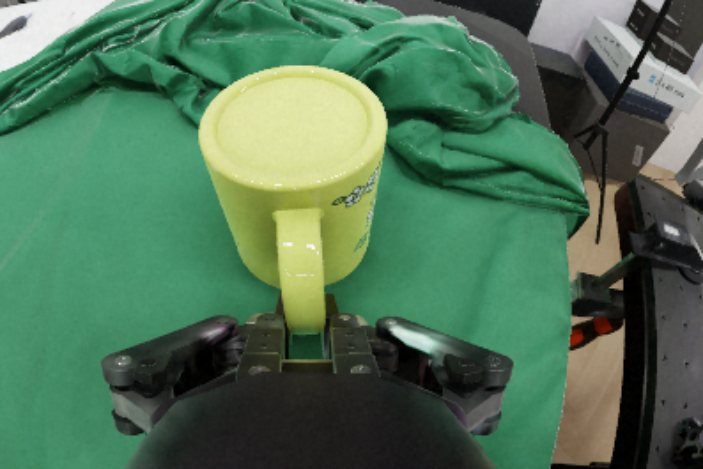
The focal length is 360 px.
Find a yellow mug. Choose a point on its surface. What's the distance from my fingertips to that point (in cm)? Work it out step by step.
Where the fingertips would meet: pixel (307, 311), depth ≈ 18.5 cm
Yellow mug: pixel (293, 142), depth ≈ 14.5 cm
Forward = object depth - fingertip depth = 14.5 - 18.5 = -4.0 cm
Right of the fingertips ≈ -0.6 cm
Down from the fingertips ≈ -8.2 cm
Total distance = sqrt(forward^2 + right^2 + down^2) = sqrt((-4.0)^2 + (-0.6)^2 + (-8.2)^2) = 9.1 cm
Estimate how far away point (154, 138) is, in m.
0.284
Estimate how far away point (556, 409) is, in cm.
15.2
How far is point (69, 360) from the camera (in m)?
0.176
